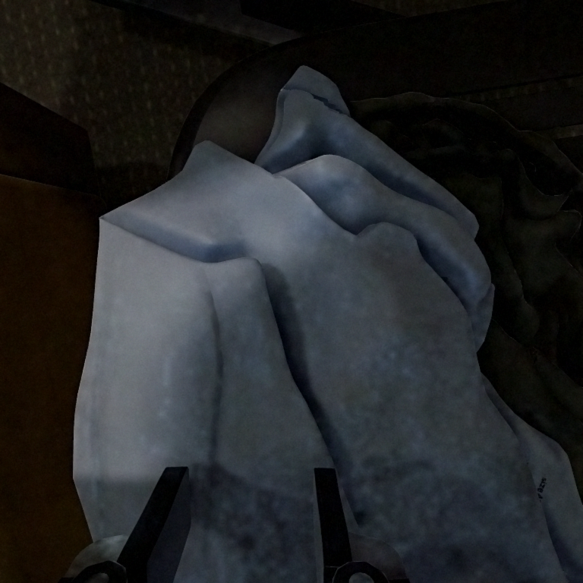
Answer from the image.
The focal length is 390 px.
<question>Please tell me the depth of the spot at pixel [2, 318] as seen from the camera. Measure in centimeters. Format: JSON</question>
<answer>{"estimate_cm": 33.9}</answer>
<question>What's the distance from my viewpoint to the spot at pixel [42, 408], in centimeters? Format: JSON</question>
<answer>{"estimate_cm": 37.5}</answer>
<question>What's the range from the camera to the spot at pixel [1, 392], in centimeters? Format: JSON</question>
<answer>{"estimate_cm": 32.9}</answer>
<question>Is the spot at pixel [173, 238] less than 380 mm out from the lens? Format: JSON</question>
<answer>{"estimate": true}</answer>
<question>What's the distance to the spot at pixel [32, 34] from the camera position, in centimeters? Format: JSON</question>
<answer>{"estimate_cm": 63.8}</answer>
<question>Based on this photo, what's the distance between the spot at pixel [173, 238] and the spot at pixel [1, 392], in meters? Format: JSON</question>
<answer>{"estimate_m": 0.286}</answer>
